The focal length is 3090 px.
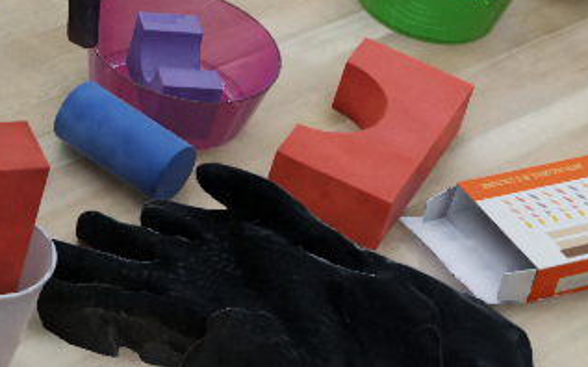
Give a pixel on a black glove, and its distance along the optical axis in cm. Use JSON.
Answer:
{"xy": [240, 303], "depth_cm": 166.8}

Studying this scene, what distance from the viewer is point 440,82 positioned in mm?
1884

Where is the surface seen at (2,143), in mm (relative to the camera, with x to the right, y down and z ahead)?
(-143, -20, 1517)

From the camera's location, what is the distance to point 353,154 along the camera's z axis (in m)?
1.800

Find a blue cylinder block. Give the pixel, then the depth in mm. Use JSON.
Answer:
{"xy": [130, 149], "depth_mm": 1760}

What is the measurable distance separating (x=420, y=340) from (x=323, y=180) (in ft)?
0.463

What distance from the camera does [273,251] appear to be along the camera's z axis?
168.3 cm

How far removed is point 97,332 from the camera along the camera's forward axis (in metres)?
1.656

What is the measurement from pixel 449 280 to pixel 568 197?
100 mm

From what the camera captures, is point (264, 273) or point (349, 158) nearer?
point (264, 273)

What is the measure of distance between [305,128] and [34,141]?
314 mm

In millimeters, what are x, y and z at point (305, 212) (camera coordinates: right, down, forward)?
(6, 16, 1710)

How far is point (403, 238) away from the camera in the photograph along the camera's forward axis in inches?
71.25

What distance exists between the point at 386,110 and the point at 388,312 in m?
0.195

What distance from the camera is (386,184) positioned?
1785 mm

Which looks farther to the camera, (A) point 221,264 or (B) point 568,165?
(B) point 568,165

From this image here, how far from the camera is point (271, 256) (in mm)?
1683

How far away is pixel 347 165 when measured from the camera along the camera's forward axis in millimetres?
1790
